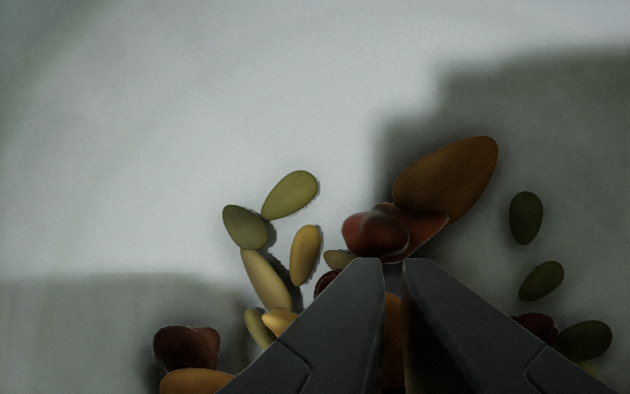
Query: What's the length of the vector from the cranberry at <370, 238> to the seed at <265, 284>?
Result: Estimated: 0.020 m.
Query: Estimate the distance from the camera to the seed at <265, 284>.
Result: Approximately 0.123 m.
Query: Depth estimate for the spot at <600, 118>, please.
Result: Depth: 0.125 m.
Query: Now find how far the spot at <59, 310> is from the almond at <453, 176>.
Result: It's about 0.072 m.
